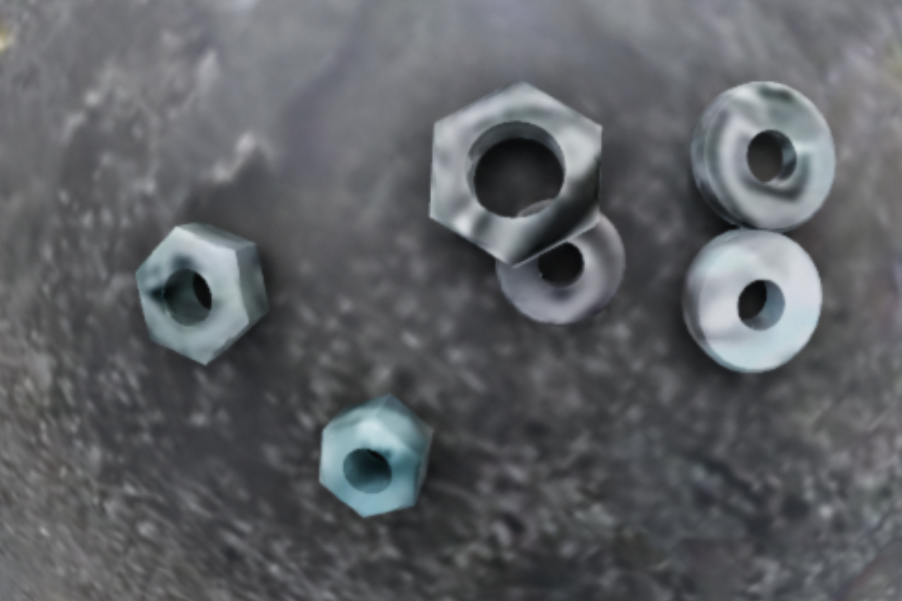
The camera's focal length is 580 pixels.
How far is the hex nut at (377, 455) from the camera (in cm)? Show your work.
Real size ~ 1.8 cm
Edges: (341, 498), (414, 413)
Size in the image = sqrt((414 - 341)**2 + (498 - 413)**2) = 112 px
Distance = focal length * real size / size in the image = 580 * 1.8 / 112 = 9.3 cm
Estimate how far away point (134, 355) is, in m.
0.090
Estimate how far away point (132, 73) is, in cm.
7.3
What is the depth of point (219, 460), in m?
0.098
